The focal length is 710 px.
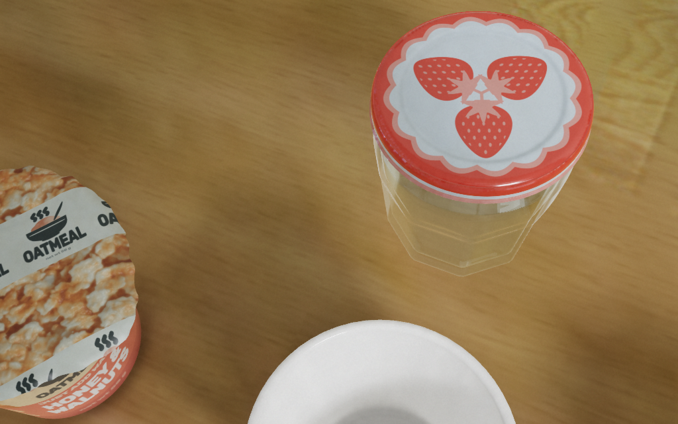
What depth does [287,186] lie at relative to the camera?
35.7cm

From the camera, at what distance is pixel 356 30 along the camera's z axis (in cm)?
40.1

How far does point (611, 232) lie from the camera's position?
334mm

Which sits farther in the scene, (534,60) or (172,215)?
(172,215)

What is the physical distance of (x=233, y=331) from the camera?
0.32 meters

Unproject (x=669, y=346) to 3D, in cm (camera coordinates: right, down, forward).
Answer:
(14.3, 5.8, 30.7)

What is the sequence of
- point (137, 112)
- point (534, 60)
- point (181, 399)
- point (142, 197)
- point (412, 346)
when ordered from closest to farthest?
point (412, 346)
point (534, 60)
point (181, 399)
point (142, 197)
point (137, 112)

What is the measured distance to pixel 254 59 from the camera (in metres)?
0.40

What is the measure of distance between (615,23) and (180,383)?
11.65 inches

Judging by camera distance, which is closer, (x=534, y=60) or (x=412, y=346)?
(x=412, y=346)

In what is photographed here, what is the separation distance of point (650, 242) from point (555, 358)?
0.07m

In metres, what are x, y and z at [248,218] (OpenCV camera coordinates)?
(-0.044, 0.003, 0.350)

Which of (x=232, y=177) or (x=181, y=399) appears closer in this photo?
(x=181, y=399)

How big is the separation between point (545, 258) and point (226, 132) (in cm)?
17.3

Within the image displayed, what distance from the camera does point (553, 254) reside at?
0.33 metres

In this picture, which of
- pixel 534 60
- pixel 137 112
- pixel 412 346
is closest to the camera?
pixel 412 346

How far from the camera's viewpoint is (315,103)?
379 mm

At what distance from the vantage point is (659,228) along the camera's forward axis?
33.3 centimetres

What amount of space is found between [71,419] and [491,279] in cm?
19.7

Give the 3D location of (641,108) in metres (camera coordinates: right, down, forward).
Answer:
(0.155, -0.053, 0.364)

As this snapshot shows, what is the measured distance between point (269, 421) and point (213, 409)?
0.09 metres

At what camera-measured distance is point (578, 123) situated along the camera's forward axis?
25.1 centimetres

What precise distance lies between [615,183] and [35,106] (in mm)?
308
